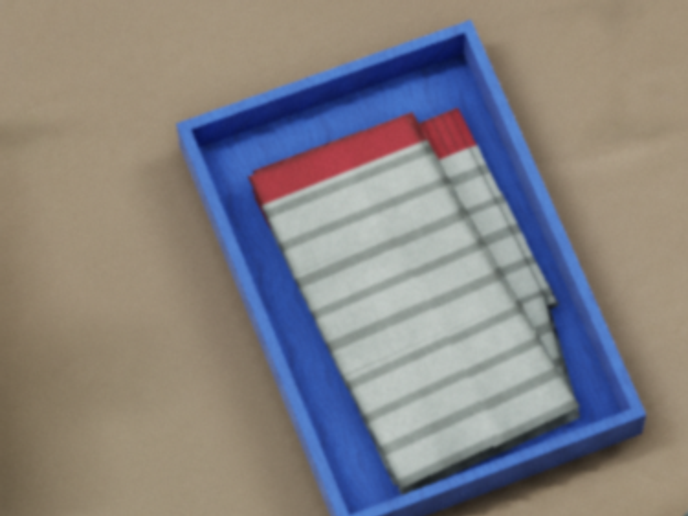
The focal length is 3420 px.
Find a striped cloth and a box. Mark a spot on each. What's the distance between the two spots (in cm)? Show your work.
Striped cloth: pixel (389, 248), depth ≈ 236.9 cm
Box: pixel (283, 338), depth ≈ 236.1 cm
Difference in the image plane ≈ 9.6 cm
Depth difference = 236.9 - 236.1 = 0.8 cm
Straight-line distance = √(difference in the image plane² + depth difference²) = √(9.6² + 0.8²) = 9.6 cm
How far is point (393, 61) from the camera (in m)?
2.405
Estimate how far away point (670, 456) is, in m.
2.351
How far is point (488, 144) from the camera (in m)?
2.419
